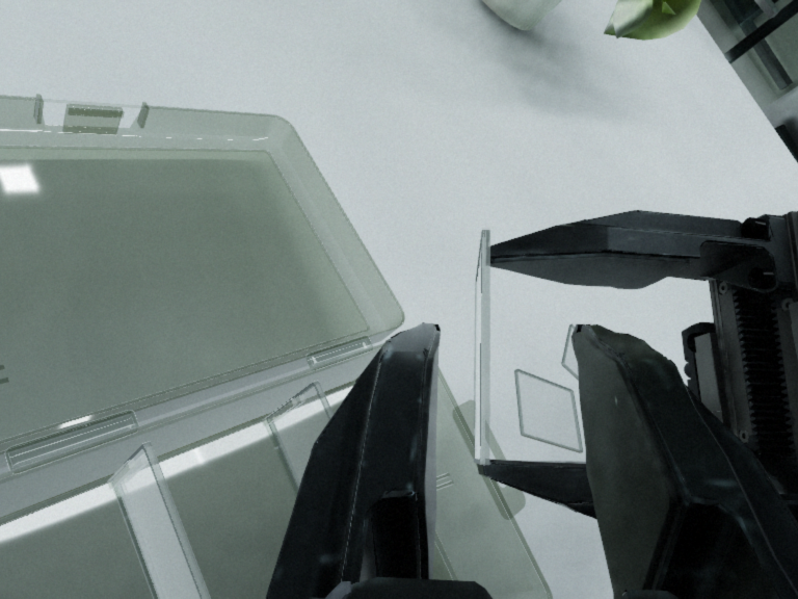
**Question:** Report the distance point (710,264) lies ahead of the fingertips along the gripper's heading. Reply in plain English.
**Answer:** That'd be 2.0 inches.

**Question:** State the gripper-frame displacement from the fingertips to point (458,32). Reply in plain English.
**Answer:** Estimate: 0.7 inches to the left, 0.9 inches up and 17.7 inches forward.

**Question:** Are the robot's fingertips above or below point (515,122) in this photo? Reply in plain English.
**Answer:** The robot's fingertips appear below point (515,122) in the photo.

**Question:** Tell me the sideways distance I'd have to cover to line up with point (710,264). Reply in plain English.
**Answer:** Estimate: 2.4 inches to the right.

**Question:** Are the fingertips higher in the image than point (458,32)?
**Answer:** No.

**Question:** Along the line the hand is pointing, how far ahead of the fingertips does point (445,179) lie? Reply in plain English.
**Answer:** Something like 10.4 inches.

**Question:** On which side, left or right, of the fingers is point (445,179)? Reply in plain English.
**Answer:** Pretty sure it's left.

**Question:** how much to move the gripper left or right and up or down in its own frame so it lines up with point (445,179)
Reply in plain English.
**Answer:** The in-plane displacement from the gripper axis to point (445,179) amounts to 0.8 inches to the left and 2.1 inches down.

